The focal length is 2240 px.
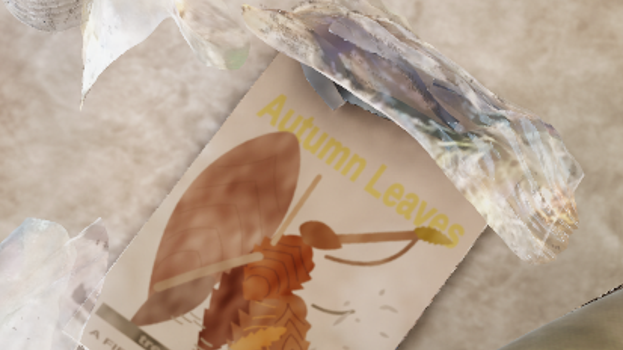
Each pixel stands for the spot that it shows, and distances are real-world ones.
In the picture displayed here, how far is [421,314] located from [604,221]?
0.115m

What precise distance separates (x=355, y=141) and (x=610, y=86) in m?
0.147

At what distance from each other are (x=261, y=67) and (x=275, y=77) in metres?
0.013

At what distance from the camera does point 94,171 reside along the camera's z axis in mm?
1235

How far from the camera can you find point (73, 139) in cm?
124.0

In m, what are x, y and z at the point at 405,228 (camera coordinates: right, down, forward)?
(0.051, 0.029, 1.222)

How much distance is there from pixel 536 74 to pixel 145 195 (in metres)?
0.229

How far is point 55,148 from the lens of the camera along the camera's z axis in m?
1.239

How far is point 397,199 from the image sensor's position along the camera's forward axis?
1227 mm

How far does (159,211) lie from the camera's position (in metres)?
1.222

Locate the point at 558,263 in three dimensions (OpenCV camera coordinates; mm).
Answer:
(135, 48, 1225)

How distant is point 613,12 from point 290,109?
0.631 feet

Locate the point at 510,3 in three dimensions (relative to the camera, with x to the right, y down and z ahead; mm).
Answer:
(112, -97, 1270)

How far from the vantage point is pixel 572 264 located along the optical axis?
1225 mm

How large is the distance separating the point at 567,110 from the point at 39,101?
0.294 m

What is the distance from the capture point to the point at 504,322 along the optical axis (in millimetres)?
1214

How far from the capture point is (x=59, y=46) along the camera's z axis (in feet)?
4.123

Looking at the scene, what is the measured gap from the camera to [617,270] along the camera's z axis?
1.224 meters
